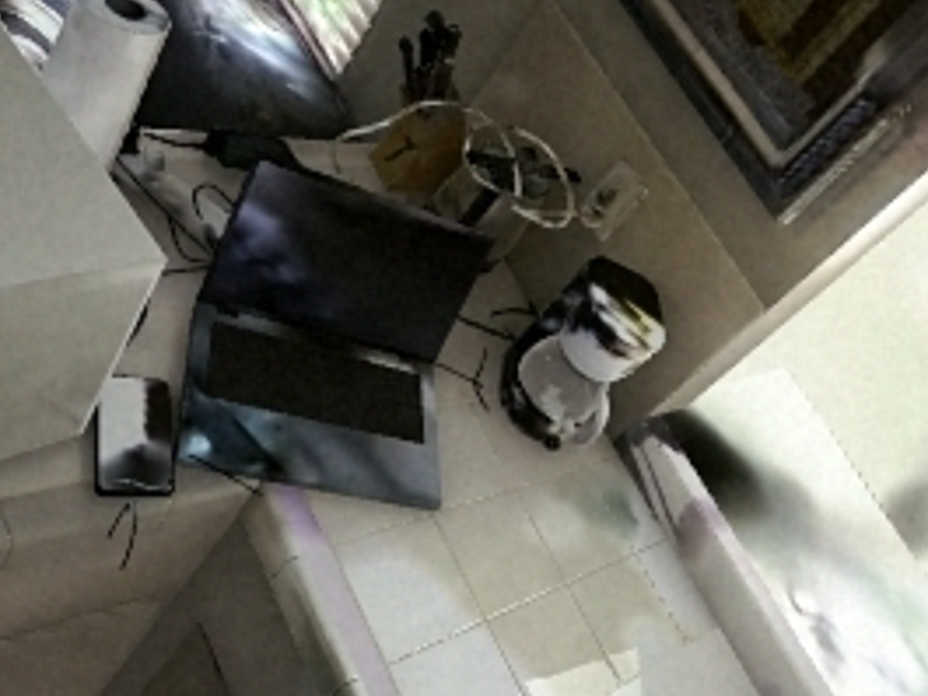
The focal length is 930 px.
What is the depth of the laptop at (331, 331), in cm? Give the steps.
Physical size ≈ 37.4 cm
Edge pixels: (300, 485), (361, 189)
Apparent size = sqrt((361 - 300)^2 + (485 - 189)^2) = 302 px
Distance from the camera = focal length * physical size / apparent size = 930 * 37.4 / 302 = 115.2 cm
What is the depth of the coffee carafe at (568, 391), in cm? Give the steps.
Physical size ≈ 16.1 cm
Edge pixels: (529, 351), (603, 426)
Apparent size = sqrt((603 - 529)^2 + (426 - 351)^2) = 105 px
Distance from the camera = focal length * physical size / apparent size = 930 * 16.1 / 105 = 142.6 cm
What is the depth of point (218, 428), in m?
1.08
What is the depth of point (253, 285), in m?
1.18
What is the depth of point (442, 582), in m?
1.16
